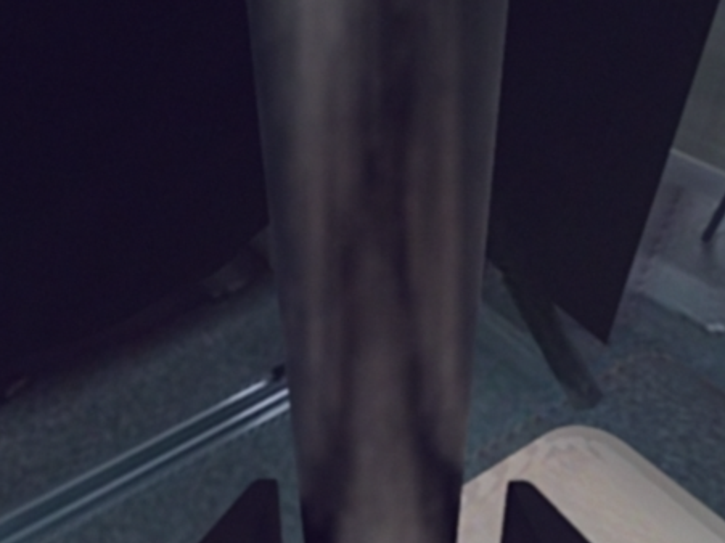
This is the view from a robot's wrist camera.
the pole stand located at x=381, y=172 camera range (centimetres): 5.3
the spot at pixel x=381, y=396 z distance from camera (centimetres): 6.5
lens-to-spot at pixel x=365, y=519 distance (centimetres): 7.4
straight-line distance the pole stand located at x=381, y=172 to the spot at pixel x=539, y=500 (centimetres): 5.9
